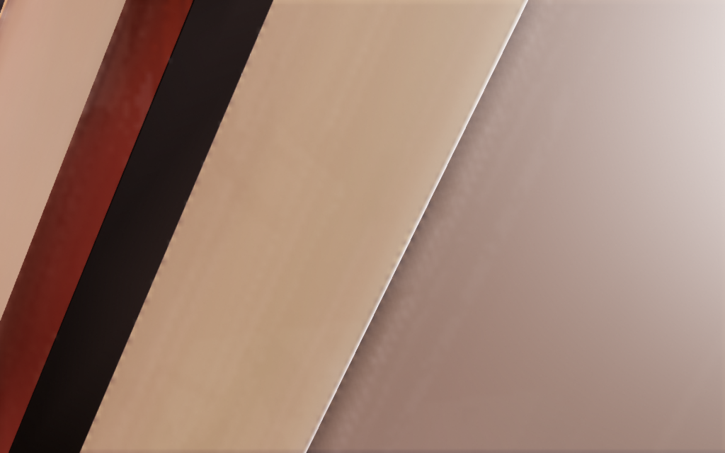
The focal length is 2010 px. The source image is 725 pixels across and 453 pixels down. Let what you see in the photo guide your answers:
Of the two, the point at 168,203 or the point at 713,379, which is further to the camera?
the point at 713,379

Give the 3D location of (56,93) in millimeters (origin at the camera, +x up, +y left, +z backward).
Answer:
(41, 94, -621)

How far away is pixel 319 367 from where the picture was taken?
745 millimetres

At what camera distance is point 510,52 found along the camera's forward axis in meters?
0.697

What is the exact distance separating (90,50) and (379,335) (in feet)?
0.617

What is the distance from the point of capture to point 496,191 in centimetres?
72.1

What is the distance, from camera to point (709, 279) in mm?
732

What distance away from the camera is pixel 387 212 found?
71.5cm

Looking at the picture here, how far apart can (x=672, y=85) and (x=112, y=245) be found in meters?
0.291

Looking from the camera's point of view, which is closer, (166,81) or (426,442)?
(166,81)

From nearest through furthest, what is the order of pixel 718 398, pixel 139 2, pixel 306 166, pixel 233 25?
pixel 233 25
pixel 139 2
pixel 306 166
pixel 718 398

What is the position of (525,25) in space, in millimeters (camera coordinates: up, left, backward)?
(69, -56, -692)

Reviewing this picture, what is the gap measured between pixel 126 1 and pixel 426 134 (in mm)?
152

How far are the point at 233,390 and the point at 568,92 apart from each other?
0.554ft

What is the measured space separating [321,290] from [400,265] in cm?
3.1

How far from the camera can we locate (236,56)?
1.458 feet

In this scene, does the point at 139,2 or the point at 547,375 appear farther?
the point at 547,375

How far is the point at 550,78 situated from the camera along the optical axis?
0.701 m

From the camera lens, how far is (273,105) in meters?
0.699

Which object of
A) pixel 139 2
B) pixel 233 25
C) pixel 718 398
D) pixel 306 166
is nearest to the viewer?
pixel 233 25

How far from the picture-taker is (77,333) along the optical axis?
477 mm

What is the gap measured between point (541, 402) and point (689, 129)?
0.403 ft

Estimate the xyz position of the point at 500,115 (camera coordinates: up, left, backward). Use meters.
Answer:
(0.039, -0.049, -0.708)
